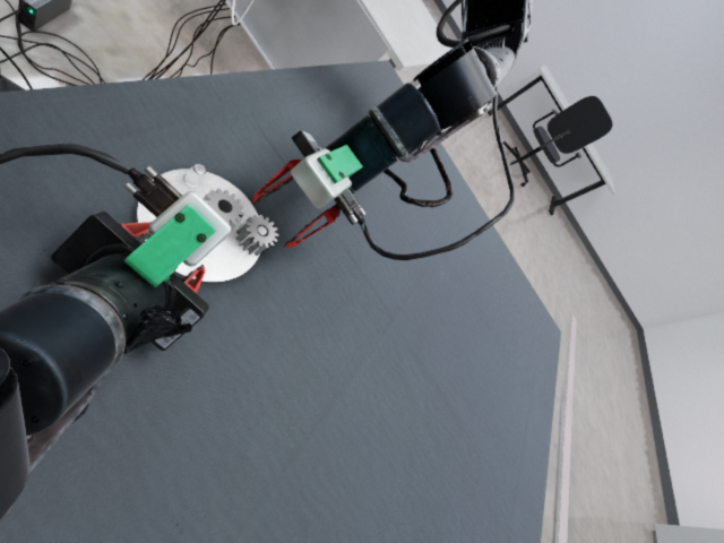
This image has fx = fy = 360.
The charger at (44, 7) is at a depth of 116.0 centimeters.
The silver planetary gear at (259, 246) is at a depth of 40.5 centimeters.
Pixel (362, 264) is at a depth of 56.7 centimeters.
Pixel (536, 534) is at a depth of 63.1 centimeters.
